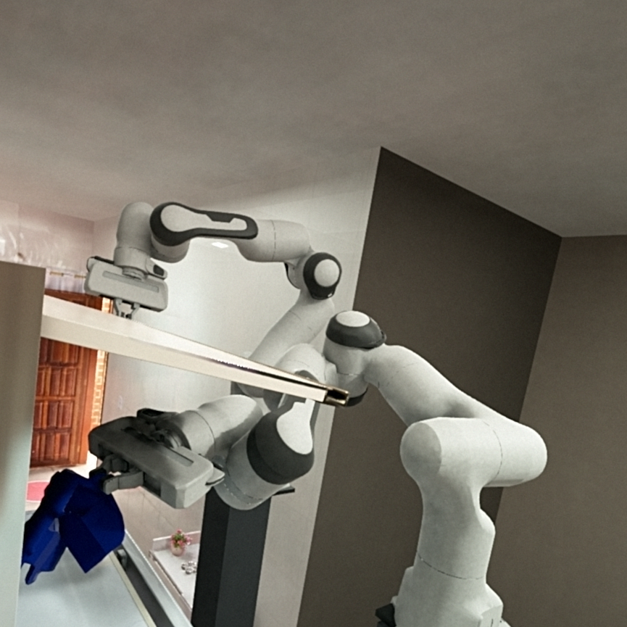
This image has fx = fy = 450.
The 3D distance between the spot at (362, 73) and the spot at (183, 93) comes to 0.7 m.
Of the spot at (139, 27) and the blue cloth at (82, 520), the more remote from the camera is the spot at (139, 27).
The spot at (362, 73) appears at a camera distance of 1.5 m.
